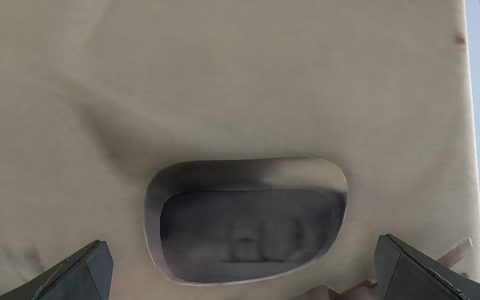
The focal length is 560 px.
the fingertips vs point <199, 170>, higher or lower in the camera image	lower
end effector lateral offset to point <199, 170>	left: 0.011 m
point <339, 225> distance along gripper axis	0.006 m
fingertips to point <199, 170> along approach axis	0.012 m
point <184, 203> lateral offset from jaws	left: 0.015 m
